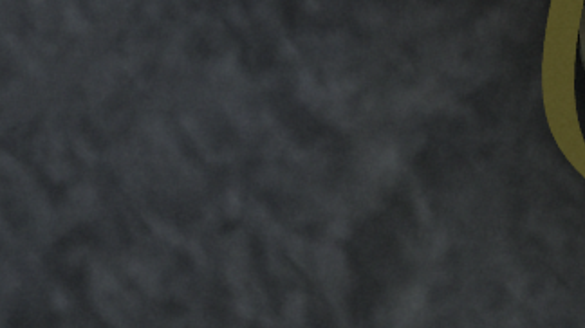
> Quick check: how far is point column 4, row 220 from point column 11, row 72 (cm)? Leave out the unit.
2
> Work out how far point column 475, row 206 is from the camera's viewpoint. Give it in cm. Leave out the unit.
18
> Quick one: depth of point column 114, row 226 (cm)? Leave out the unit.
17
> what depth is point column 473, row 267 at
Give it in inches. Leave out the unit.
7
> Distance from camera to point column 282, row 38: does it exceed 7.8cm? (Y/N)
Y
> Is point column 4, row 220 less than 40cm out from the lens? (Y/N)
Y
